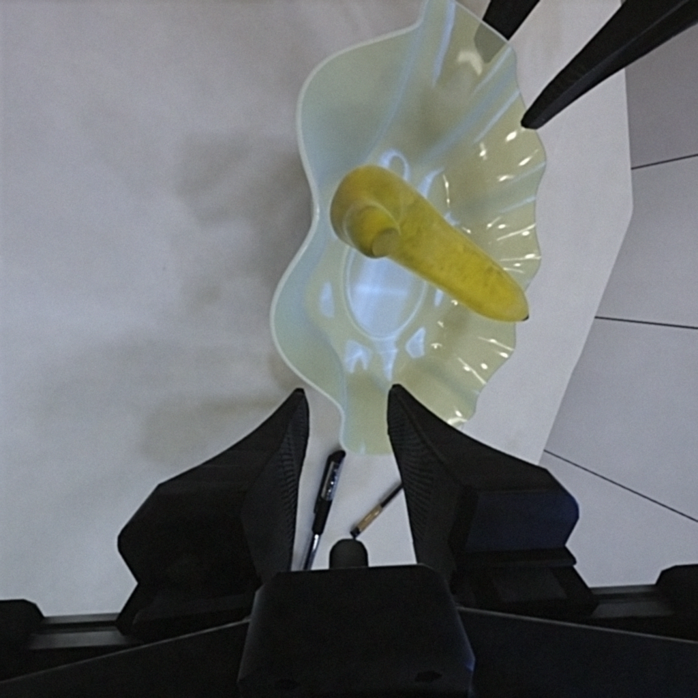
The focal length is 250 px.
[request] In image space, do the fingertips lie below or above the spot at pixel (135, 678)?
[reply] above
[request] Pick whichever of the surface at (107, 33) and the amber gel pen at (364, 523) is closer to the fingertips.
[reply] the surface at (107, 33)
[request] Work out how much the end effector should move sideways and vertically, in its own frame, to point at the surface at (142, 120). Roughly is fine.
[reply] 3 inches left / 4 inches up
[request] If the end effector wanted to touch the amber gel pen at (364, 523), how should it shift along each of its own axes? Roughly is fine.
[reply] 1 inch right / 7 inches down / 2 inches forward
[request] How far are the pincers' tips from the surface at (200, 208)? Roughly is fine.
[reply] 4 inches
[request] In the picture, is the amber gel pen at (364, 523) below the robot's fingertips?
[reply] yes
